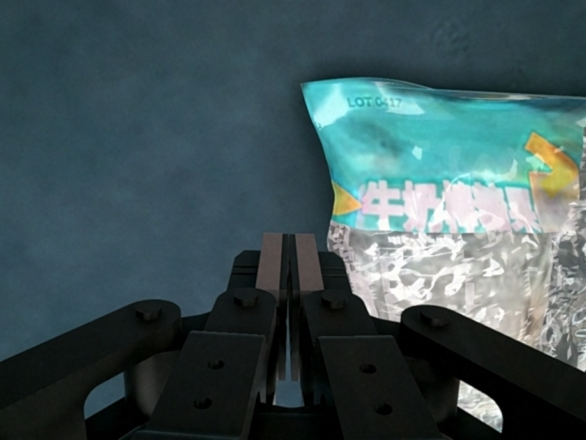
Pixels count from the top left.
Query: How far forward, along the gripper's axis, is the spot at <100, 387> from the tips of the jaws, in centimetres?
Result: about 13.9 centimetres
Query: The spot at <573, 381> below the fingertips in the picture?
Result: yes
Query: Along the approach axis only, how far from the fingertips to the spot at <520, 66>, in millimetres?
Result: about 165 millimetres
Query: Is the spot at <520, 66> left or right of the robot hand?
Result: right
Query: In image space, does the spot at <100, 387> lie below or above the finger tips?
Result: below
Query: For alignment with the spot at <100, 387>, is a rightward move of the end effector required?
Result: no
